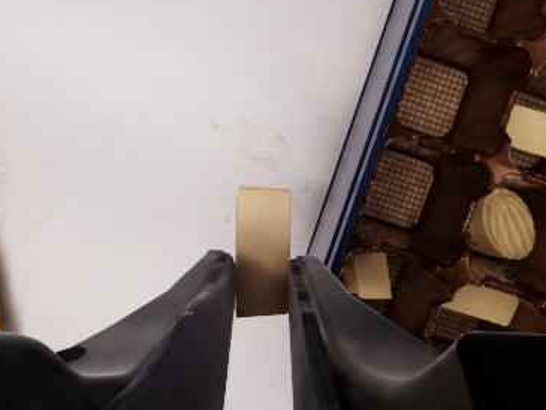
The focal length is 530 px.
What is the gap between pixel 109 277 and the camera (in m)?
0.248

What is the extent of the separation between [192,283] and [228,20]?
0.154 metres

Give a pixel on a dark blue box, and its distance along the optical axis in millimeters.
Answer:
[403, 8], 204 millimeters

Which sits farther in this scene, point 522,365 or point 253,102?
point 253,102

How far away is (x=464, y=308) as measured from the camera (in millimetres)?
226

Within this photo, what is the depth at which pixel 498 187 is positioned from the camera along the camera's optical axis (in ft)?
0.737

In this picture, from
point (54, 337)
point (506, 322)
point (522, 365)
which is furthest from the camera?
point (54, 337)

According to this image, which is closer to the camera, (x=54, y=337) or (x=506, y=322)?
(x=506, y=322)

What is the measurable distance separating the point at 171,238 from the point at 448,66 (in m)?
0.148

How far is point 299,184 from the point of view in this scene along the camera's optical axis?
0.794 feet

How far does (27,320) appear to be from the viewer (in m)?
0.250

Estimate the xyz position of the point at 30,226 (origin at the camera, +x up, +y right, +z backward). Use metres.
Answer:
(-0.009, -0.111, -0.243)

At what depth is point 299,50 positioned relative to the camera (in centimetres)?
23.3

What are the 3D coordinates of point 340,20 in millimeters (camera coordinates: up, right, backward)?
(83, 30, -231)

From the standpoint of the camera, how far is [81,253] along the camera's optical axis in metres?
0.246

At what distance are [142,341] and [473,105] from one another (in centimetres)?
18.9

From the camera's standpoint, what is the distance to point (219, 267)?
0.124 m

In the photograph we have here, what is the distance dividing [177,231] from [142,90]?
66 mm
